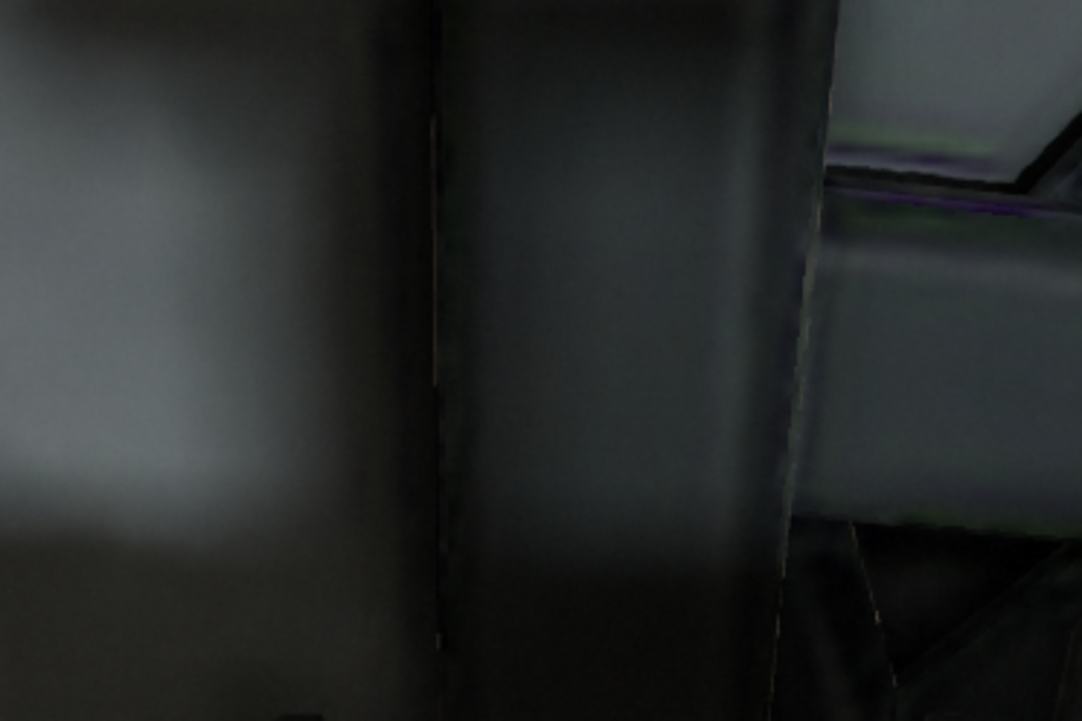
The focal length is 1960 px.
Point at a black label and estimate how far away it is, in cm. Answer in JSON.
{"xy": [618, 690], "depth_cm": 13.6}
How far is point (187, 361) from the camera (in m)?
0.13
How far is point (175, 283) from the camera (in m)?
0.13
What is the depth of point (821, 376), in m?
0.13
